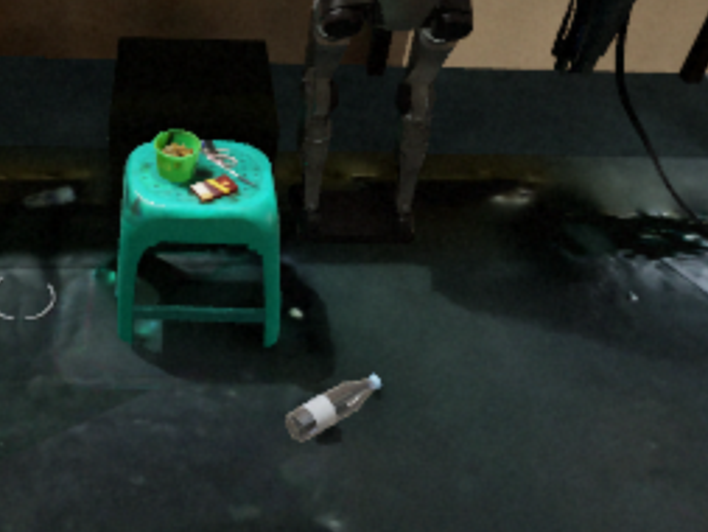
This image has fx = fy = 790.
Point <398, 217> and the plastic bottle located at <331, 413> are 0.64 m apart.
Point <320, 29> and point <594, 43> are 0.62 m apart.
Point <261, 203> and point <289, 46> are 1.23 m apart.
Point <407, 233> and point <138, 228> are 0.80 m apart.
Between point <398, 217> and the plastic bottle located at <331, 413>, the nearer to the camera turns out to be the plastic bottle located at <331, 413>.
The distance from the camera to point <138, 228> is 1.53 m.
